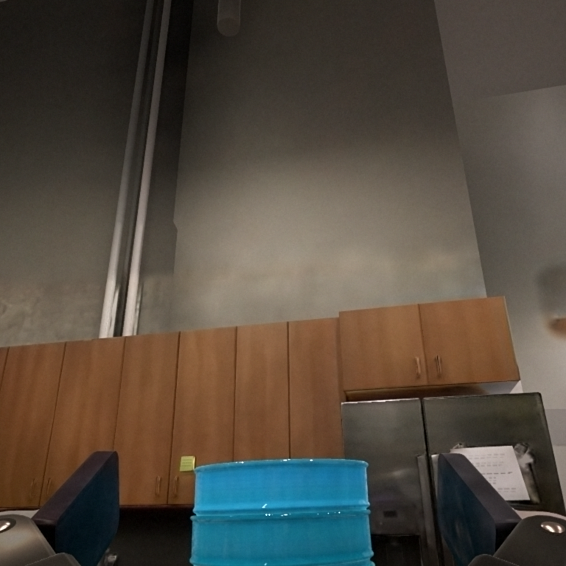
- how far from the light blue cup at pixel (x=295, y=488) are the gripper tips right now
- 4 cm.
- How far is the spot at (x=283, y=517) from me, looking through this camera?
- 18 cm.
- I need to point straight at the spot at (x=256, y=564). How much left/right, how much up/down?
- 1 cm to the left; 4 cm down.
- Relative to where the hand is now, is the spot at (x=346, y=551) left or right?
- Right.
- Which way should you move, and how far in each direction, so you point directly at the spot at (x=283, y=517)?
- 0 cm to the right; 3 cm down.
